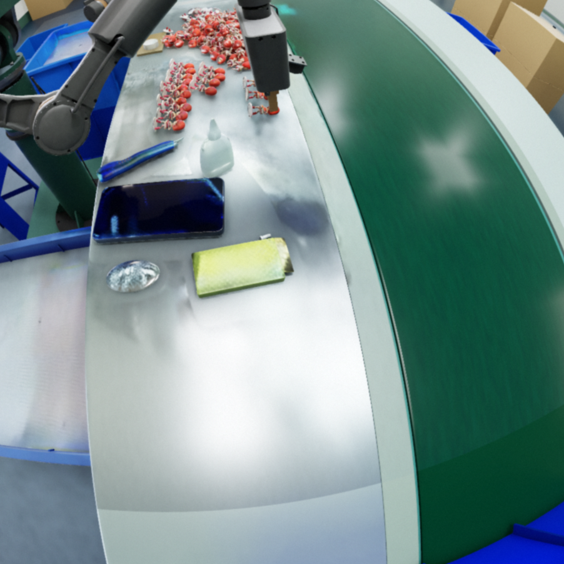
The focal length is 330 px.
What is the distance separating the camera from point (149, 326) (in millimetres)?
342

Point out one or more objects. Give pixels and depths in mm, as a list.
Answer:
- yellow sponge (228, 277): 360 mm
- green conveyor belt (466, 332): 380 mm
- white glue bottle (214, 164): 402 mm
- dark rectangular slab (129, 221): 377 mm
- blue crate (73, 237): 560 mm

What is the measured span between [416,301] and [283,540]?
32.0 centimetres

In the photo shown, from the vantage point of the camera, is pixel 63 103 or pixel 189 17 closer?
pixel 63 103

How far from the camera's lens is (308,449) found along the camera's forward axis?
1.014 feet

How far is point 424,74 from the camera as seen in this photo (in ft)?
2.042

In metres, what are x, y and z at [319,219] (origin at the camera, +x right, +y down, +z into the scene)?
(0.050, -0.081, 0.417)

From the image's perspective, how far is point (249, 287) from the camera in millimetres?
368

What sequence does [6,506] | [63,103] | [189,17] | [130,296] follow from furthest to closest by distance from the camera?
[6,506] > [189,17] > [130,296] > [63,103]

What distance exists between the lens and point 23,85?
1.537ft

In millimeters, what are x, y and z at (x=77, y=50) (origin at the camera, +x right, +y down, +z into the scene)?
(-859, -1045, 974)

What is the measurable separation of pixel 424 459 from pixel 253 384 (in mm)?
222

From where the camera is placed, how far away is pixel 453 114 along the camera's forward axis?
0.566m

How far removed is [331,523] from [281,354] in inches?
7.81

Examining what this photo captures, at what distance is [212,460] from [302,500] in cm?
10.5

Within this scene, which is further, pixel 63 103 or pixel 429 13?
pixel 429 13

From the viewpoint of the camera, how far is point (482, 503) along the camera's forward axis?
0.966 feet

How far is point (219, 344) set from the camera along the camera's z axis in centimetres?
34.3
